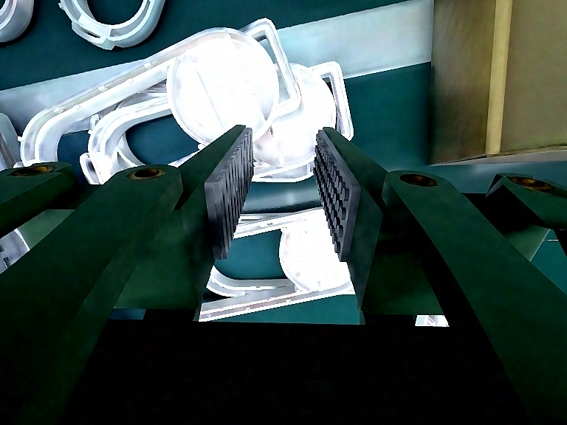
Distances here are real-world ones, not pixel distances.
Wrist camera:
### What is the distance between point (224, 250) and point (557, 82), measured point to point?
About 18.9 cm.

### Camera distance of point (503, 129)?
About 13.8 cm.

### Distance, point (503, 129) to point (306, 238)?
About 12.7 cm.

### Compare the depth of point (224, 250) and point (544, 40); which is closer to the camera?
Point (224, 250).

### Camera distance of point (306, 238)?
About 17.3 cm.

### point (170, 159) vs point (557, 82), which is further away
Point (170, 159).

